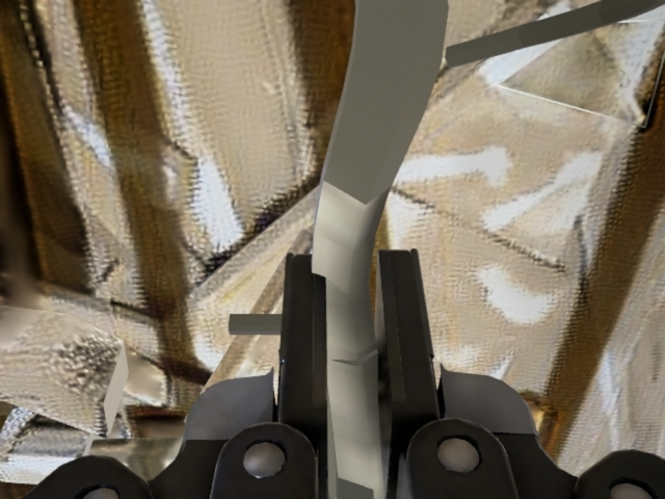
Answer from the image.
depth of the spot at (406, 140)
(1) 81 millimeters
(2) 37 millimeters
(3) 179 millimeters
(4) 393 millimeters
1

what is distance of the spot at (389, 464) to the camera
(1) 90 millimeters
(2) 127 millimeters
1

Distance of the spot at (495, 493) from the lens?
(1) 72 millimeters
(2) 46 millimeters
1

checking depth order, the spot at (375, 370) or the spot at (495, 399) nearer the camera?
(1) the spot at (375, 370)
(2) the spot at (495, 399)
2

From where this photo was taken, how far away is the spot at (426, 77)?
(1) 35 millimeters
(2) 147 millimeters
(3) 72 millimeters
(4) 17 millimeters
3

What's the depth of the spot at (283, 370) in this frame?
(1) 34 millimeters
(2) 56 millimeters
(3) 20 millimeters
(4) 93 millimeters
4

